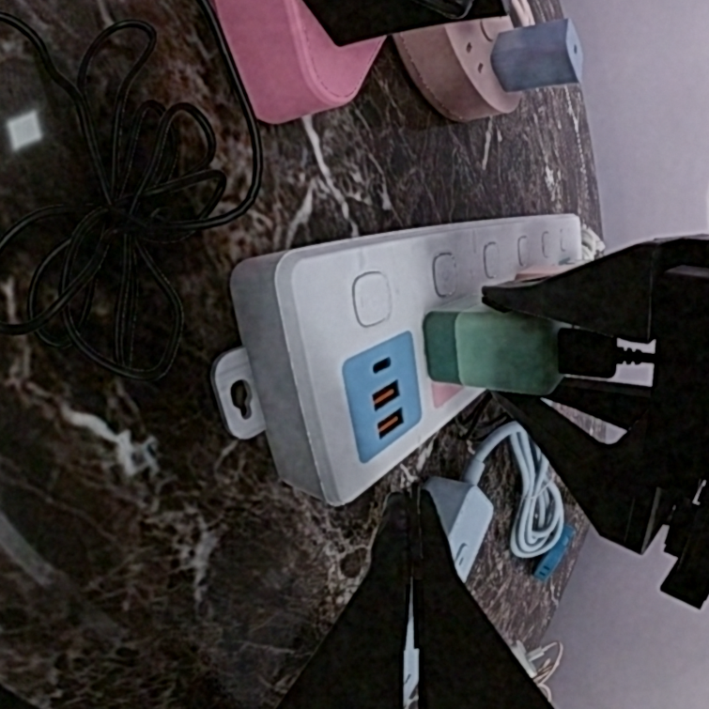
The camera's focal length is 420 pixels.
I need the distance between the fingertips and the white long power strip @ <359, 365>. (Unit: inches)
Approx. 1.7 inches

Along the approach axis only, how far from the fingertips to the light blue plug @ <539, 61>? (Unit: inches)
Approx. 6.2 inches

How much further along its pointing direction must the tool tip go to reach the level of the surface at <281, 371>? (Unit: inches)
Approx. 1.1 inches

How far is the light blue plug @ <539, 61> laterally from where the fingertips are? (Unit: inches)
2.6 inches to the right

